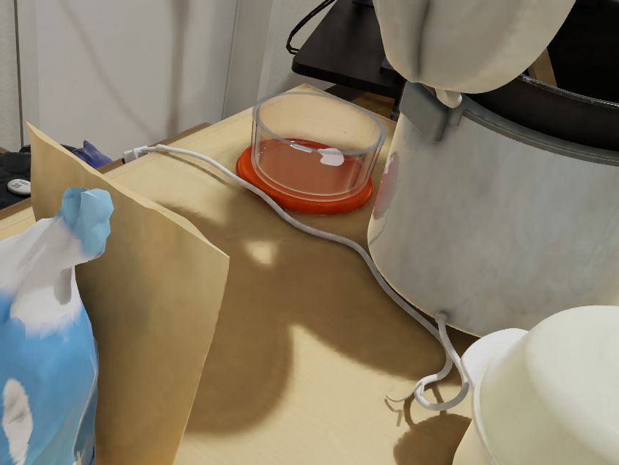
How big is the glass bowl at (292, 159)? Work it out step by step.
Actual size ≈ 13.9 cm
Opposite edges: (251, 134), (376, 159)
Size in the image = sqrt((376 - 251)^2 + (159 - 134)^2) = 127 px
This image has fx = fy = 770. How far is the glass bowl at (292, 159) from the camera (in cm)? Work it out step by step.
Distance from the camera = focal length * actual size / size in the image = 770 * 13.9 / 127 = 84.3 cm
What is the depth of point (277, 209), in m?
0.83
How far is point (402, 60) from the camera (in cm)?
57.5
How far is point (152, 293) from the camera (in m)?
0.42
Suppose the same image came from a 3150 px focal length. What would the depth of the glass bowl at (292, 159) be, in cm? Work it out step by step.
Distance from the camera = focal length * actual size / size in the image = 3150 * 13.9 / 127 = 344.8 cm
